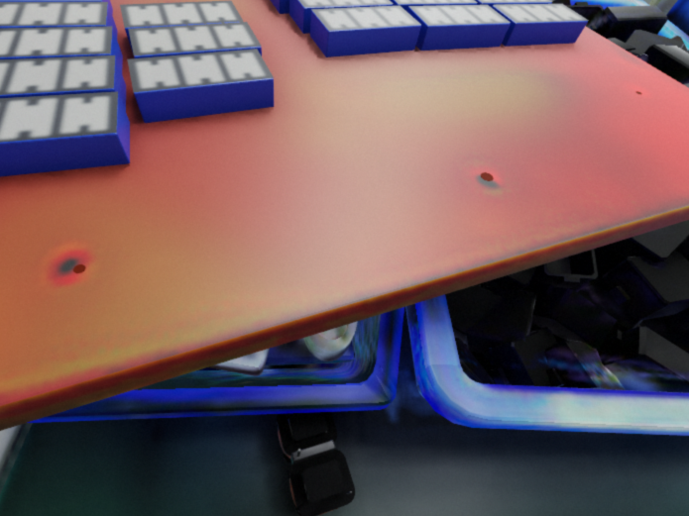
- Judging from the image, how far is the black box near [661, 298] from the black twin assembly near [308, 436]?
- Roughly 21.0 cm.
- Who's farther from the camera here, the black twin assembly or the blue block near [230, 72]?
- The black twin assembly is the farther one.
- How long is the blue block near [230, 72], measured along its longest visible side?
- Somewhere around 4.2 cm.
